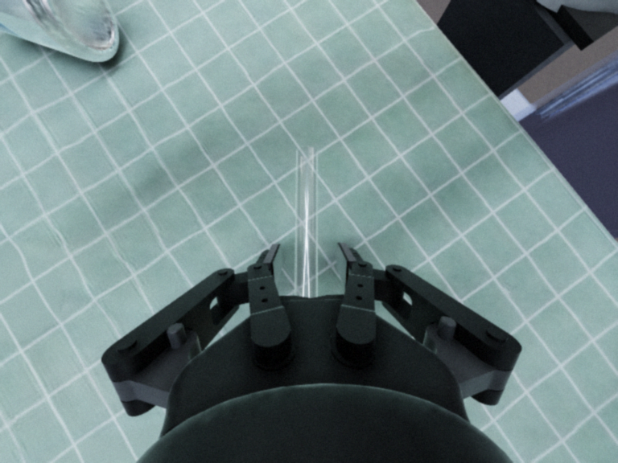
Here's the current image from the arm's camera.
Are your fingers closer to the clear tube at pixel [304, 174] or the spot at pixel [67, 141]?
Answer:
The clear tube.
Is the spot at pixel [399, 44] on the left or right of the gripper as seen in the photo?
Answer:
Right.
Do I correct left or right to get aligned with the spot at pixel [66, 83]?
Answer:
Left.
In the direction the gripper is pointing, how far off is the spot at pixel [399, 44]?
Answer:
0.098 m.
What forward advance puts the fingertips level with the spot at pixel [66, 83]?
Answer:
0.084 m.
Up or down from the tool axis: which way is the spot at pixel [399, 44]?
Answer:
Up.
